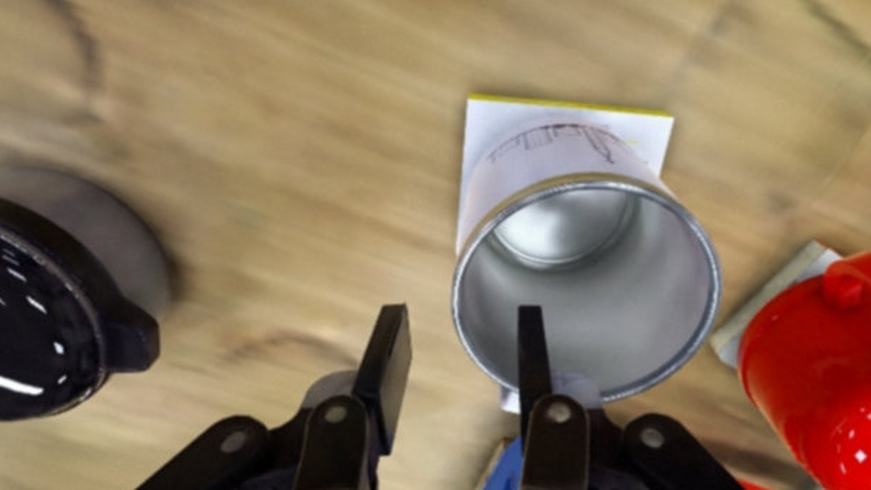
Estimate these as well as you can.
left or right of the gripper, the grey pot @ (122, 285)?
Left.

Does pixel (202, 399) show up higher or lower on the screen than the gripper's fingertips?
Lower.

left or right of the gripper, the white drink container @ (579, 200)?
Right.

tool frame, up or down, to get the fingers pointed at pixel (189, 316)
Down.

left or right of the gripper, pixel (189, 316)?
Left.

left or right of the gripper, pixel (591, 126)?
Right.

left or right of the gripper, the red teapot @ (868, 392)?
Right.

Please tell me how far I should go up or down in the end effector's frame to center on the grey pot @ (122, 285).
Down by 37 mm.

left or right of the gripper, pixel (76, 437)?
Left.

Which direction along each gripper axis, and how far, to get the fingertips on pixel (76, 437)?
Left by 294 mm, then down by 193 mm, then forward by 116 mm.

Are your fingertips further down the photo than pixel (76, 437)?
No.

